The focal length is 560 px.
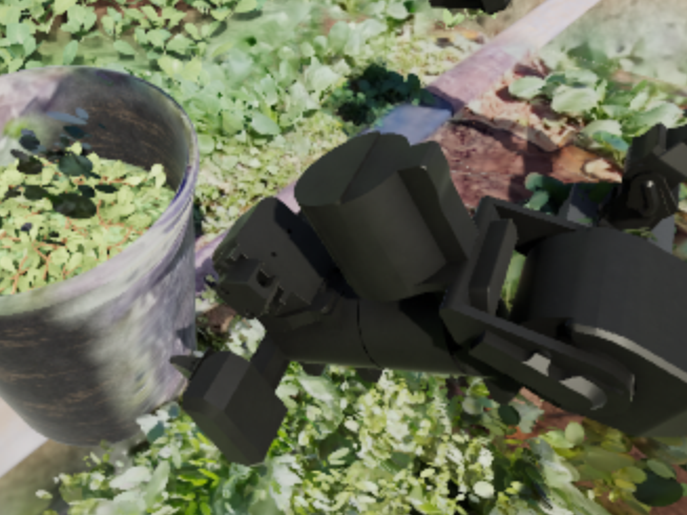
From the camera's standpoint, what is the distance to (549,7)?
5.380 feet

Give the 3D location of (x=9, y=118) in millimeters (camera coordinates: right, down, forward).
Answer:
(-405, -167, 587)

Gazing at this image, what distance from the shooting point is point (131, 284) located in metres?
0.453

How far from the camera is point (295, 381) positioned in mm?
692

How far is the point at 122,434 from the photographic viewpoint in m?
0.661

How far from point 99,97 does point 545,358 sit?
55.5 centimetres

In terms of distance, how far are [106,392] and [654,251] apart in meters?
0.495

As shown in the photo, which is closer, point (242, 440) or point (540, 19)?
point (242, 440)

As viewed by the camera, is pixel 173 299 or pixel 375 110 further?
pixel 375 110

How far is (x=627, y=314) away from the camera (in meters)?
0.252

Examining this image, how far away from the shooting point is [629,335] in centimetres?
24.6

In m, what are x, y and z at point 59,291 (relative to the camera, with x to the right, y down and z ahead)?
(-0.218, 0.028, 0.389)

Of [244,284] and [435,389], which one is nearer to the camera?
[244,284]

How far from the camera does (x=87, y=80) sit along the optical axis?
58.8cm

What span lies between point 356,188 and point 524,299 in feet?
0.285

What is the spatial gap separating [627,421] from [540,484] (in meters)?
0.426

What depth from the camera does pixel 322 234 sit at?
0.267 m
